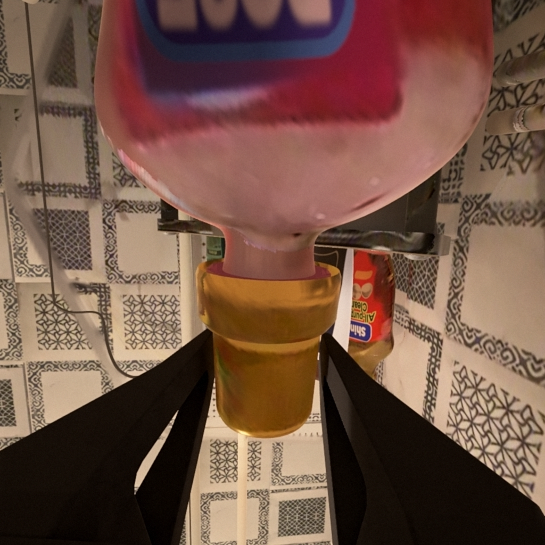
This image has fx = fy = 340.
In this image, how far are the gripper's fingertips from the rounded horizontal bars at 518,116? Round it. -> 26 centimetres
